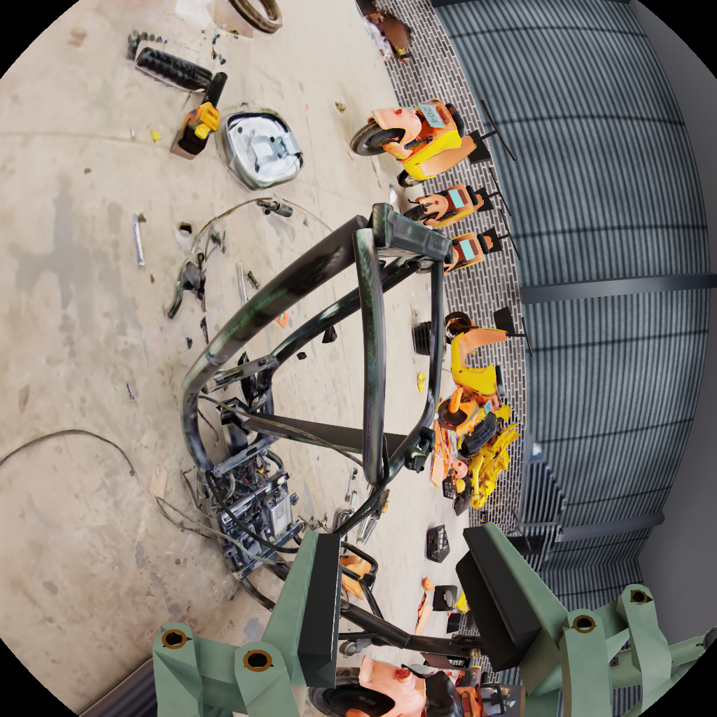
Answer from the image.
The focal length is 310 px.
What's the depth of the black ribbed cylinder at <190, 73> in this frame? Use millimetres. about 454 mm
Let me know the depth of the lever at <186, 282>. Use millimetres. about 564 mm
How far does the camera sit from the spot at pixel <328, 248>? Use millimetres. about 242 mm
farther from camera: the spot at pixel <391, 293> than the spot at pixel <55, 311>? yep
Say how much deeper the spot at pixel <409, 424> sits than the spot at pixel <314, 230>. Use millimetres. about 929 mm
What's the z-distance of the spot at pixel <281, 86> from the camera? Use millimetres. about 919 mm
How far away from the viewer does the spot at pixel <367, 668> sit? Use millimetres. about 627 mm
